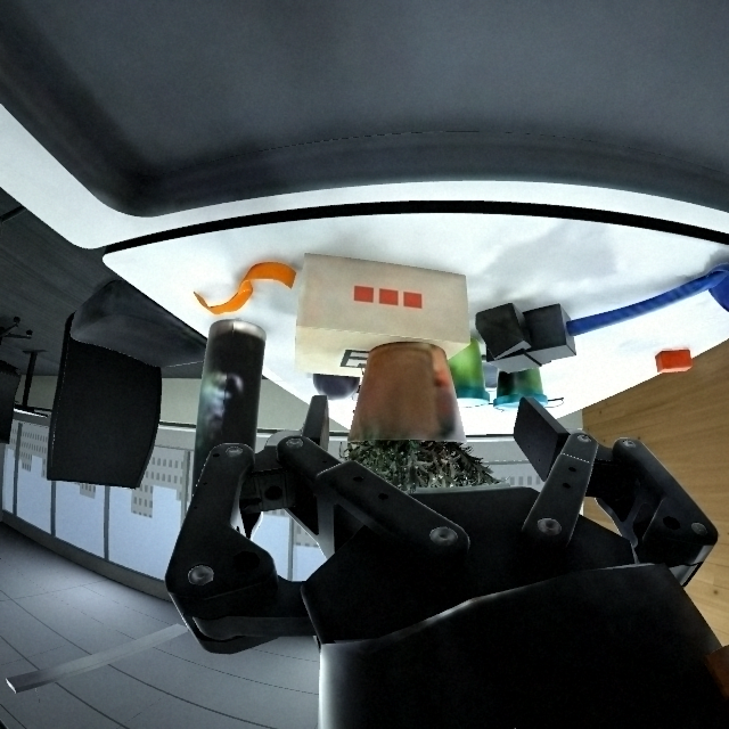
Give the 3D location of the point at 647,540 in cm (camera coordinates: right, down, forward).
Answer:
(7.7, 4.8, 7.2)

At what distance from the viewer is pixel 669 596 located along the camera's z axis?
1.27 inches

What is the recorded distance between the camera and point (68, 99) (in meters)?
0.101

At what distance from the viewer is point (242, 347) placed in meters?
0.391

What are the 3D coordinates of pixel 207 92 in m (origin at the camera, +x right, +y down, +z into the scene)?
(-0.067, -0.116, 0.119)

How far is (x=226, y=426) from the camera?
0.364 metres

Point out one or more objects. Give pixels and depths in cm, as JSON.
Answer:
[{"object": "beige box", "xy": [436, 303], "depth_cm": 27.9}, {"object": "orange block", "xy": [665, 363], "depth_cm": 42.5}]

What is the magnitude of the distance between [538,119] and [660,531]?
16.3 centimetres

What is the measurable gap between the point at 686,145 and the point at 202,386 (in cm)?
45.7

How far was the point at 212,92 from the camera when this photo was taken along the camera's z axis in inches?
4.68

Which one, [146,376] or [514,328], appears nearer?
[514,328]

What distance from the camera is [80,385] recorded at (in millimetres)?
1093

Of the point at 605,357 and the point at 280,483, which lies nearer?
the point at 280,483

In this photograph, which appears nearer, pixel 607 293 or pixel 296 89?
pixel 296 89

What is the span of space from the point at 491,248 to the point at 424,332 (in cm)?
8.0

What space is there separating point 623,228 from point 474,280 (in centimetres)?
13.3

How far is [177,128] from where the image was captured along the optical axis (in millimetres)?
135

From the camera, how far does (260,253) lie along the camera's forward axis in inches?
10.63
